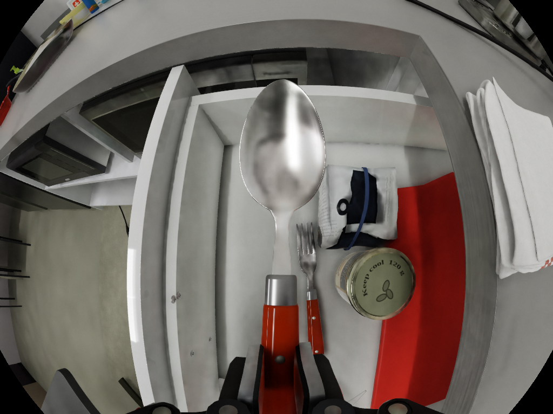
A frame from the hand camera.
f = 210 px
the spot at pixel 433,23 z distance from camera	0.150m
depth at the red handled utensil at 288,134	0.101m
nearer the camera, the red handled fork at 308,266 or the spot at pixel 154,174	The spot at pixel 154,174
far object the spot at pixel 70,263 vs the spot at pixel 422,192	The spot at pixel 70,263
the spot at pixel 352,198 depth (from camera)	0.232m
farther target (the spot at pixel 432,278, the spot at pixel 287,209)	The spot at pixel 432,278
